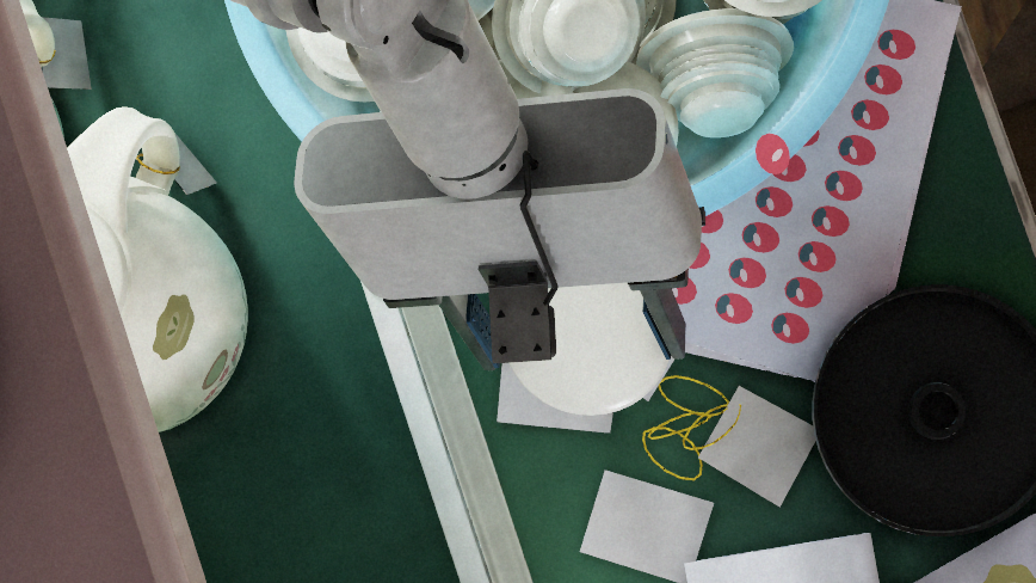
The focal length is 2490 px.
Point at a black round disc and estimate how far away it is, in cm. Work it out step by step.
Location: (922, 390)
Edge pixels: (923, 285), (923, 534)
Apparent size = 534 - 285 = 249 px
Actual size ~ 13.9 cm
Distance = focal length * actual size / apparent size = 2490 * 13.9 / 249 = 139.0 cm
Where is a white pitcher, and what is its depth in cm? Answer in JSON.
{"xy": [197, 333], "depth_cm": 131.8}
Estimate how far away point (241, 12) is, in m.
1.315
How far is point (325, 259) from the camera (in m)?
1.440
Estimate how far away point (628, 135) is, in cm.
104.0
